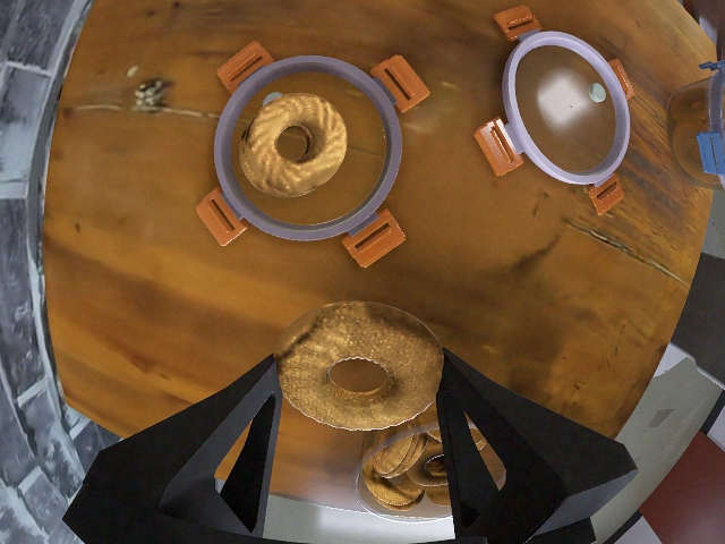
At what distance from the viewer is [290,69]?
17.1 centimetres

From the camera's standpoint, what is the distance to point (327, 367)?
103 mm

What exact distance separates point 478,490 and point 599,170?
230mm

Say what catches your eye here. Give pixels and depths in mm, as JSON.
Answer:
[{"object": "ring biscuits", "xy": [416, 371], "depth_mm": 100}, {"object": "ring biscuit", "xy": [424, 440], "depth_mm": 193}, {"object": "clear lid", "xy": [569, 129], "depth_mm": 181}]

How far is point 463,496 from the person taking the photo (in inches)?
2.99

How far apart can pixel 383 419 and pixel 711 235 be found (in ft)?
3.079

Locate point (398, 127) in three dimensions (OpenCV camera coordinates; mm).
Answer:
(21, -86, 175)

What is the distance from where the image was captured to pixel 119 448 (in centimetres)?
4.2

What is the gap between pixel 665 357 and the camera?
20.16 inches

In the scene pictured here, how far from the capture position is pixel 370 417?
114mm

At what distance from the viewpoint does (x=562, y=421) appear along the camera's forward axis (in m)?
0.052

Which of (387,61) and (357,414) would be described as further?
(387,61)

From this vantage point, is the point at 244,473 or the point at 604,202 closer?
the point at 244,473

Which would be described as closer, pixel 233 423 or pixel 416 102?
pixel 233 423

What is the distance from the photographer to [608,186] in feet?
0.629

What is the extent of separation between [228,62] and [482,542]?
24.8cm

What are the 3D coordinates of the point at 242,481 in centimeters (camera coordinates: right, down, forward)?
(-3.8, 6.6, 8.0)
